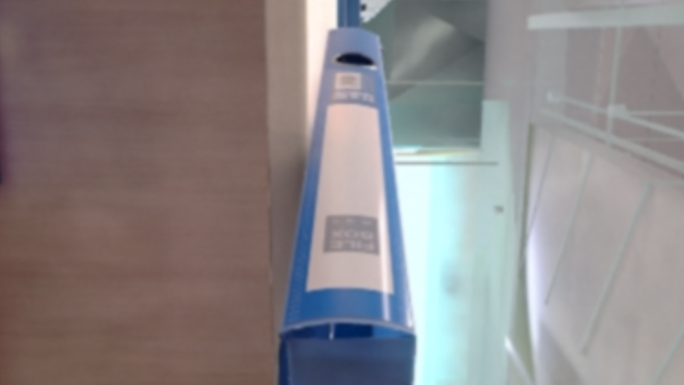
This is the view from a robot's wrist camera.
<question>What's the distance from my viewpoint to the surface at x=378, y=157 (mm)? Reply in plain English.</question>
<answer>Looking through the camera, the surface at x=378, y=157 is about 255 mm away.</answer>
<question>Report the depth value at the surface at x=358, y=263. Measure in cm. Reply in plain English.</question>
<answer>Measured from the camera, the surface at x=358, y=263 is 18.6 cm away.</answer>
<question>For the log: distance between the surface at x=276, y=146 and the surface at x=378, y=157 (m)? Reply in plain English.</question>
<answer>Between the surface at x=276, y=146 and the surface at x=378, y=157, the distance is 0.046 m.</answer>
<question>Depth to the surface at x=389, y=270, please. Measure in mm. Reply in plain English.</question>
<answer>The distance between the lens and the surface at x=389, y=270 is 186 mm.</answer>
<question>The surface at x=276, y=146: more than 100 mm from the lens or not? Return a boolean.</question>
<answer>true</answer>
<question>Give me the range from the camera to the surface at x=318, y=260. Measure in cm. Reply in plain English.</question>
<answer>The surface at x=318, y=260 lies at roughly 18.9 cm from the camera.</answer>
